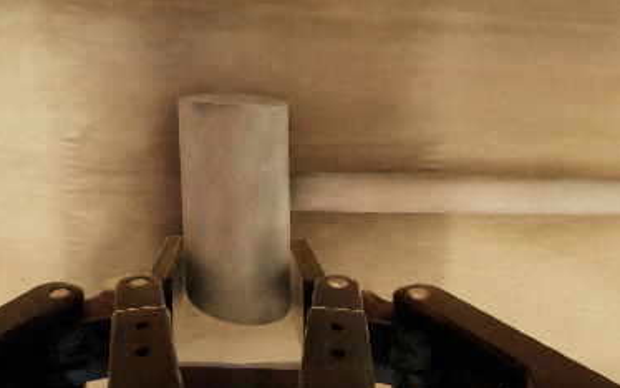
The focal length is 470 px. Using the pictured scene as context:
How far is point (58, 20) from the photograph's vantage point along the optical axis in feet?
0.481

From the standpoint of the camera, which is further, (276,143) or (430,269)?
(430,269)

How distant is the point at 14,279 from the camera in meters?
0.165

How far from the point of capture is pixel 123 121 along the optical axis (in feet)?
0.520

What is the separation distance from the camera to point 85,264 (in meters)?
0.168

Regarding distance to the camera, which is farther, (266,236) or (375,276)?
(375,276)

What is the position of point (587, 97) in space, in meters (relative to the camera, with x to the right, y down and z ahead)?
(0.096, -0.037, 0.184)

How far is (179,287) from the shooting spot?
14.0 centimetres

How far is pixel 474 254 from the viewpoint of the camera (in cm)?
19.1

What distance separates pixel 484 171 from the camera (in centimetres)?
18.4

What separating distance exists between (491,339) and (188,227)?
83 millimetres

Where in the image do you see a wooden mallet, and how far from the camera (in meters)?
(231,237), 0.135 meters

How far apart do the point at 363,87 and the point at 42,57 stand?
0.116 meters

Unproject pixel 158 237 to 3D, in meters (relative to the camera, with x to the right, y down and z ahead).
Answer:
(-0.058, 0.015, 0.170)

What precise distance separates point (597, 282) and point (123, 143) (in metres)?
0.182

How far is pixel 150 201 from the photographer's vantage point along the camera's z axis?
16.6cm

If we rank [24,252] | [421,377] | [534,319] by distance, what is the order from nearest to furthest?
[421,377]
[24,252]
[534,319]

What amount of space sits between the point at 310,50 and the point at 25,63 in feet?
0.336
